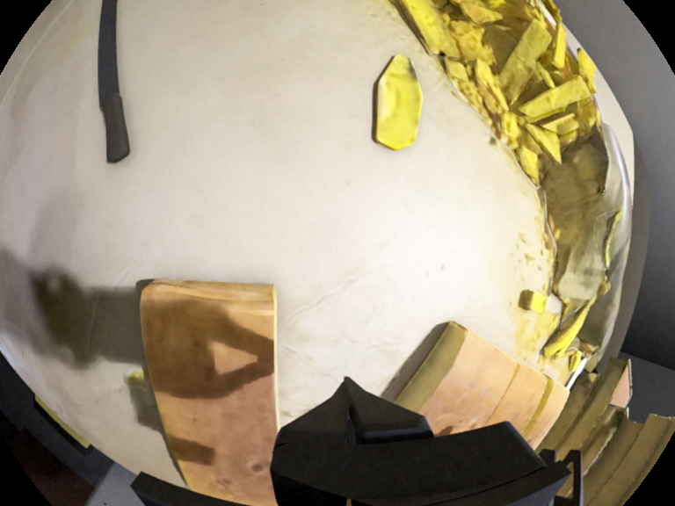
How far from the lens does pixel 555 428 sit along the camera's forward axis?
29.2cm

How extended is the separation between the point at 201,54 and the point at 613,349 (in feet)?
3.043

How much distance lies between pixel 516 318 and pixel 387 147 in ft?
0.805

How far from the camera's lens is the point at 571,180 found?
0.713 feet

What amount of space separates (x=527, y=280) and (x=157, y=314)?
0.373m

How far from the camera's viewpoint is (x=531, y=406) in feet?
0.766

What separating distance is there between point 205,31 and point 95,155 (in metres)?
0.164

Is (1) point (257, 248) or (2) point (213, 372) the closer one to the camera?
(2) point (213, 372)

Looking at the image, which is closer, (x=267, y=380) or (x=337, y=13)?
(x=267, y=380)

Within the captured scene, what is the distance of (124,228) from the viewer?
0.178 metres

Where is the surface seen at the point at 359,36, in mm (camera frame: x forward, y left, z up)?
(202, -22, 219)

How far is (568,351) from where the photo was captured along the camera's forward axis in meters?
0.285

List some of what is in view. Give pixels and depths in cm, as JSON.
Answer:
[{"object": "yellow chunk", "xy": [403, 115], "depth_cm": 20.7}, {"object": "long dark knife", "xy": [119, 131], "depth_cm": 15.5}, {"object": "crumpled mound", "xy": [594, 263], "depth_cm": 23.8}]

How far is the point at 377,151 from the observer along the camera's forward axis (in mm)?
213

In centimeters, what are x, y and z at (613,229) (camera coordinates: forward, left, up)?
(20.5, -36.1, 3.0)

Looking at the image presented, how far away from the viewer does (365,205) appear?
21.5 centimetres

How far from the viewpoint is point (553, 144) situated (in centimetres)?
21.7

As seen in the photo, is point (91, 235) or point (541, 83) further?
point (541, 83)
